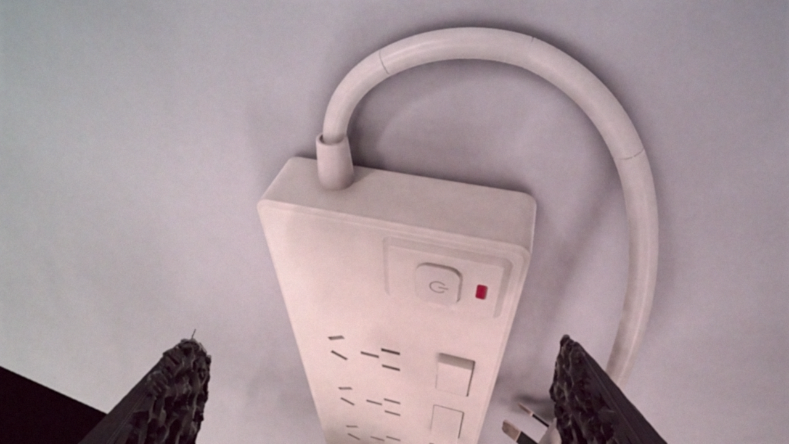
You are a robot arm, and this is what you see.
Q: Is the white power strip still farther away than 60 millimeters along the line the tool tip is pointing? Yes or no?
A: no
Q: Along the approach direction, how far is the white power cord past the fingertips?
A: 14 millimeters
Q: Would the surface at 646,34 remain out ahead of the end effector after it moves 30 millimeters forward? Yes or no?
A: yes
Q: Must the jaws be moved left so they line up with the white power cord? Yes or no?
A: no
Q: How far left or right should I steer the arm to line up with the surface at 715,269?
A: right 107 millimeters
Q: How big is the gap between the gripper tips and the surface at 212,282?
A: 151 millimeters
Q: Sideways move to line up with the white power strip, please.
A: right 15 millimeters
